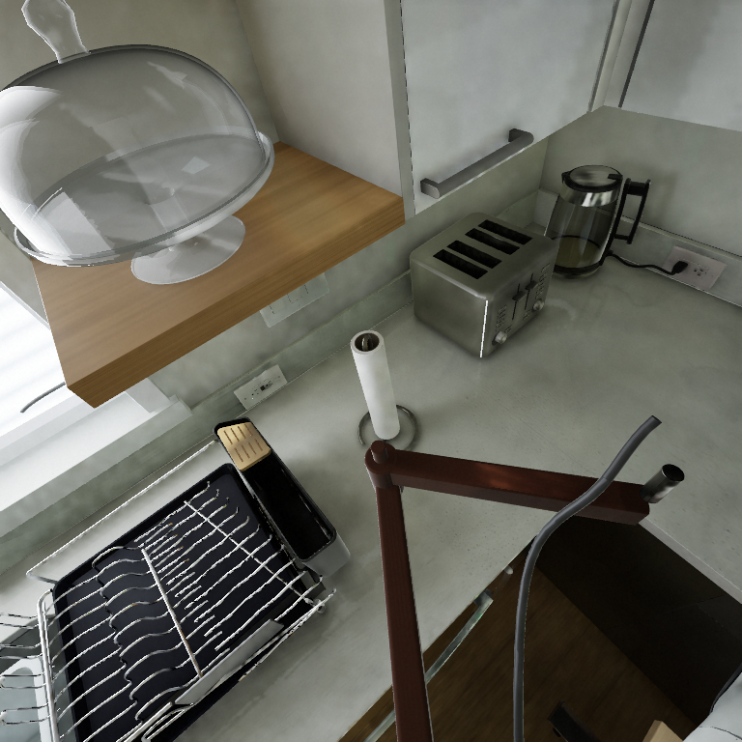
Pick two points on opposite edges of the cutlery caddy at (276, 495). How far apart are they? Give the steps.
Real size: about 35.2 cm
Opposite edges: (219, 422), (335, 571)
Apparent size = sqrt((335 - 219)^2 + (571 - 422)^2) = 189 px
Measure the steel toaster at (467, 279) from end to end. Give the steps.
Real size: about 36.5 cm
Opposite edges: (409, 257), (542, 308)
Apparent size = sqrt((542 - 409)^2 + (308 - 257)^2) = 142 px
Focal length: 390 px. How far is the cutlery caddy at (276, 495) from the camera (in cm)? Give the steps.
Distance = focal length * real size / apparent size = 390 * 35.2 / 189 = 72.6 cm
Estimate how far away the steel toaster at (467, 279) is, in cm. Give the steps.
Distance = focal length * real size / apparent size = 390 * 36.5 / 142 = 100.2 cm
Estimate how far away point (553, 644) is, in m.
1.320
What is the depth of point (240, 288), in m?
0.418
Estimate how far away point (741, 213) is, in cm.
86.6
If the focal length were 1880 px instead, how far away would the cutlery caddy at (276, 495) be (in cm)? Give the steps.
Distance = focal length * real size / apparent size = 1880 * 35.2 / 189 = 350.1 cm
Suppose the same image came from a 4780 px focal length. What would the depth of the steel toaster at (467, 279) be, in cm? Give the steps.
Distance = focal length * real size / apparent size = 4780 * 36.5 / 142 = 1228.7 cm
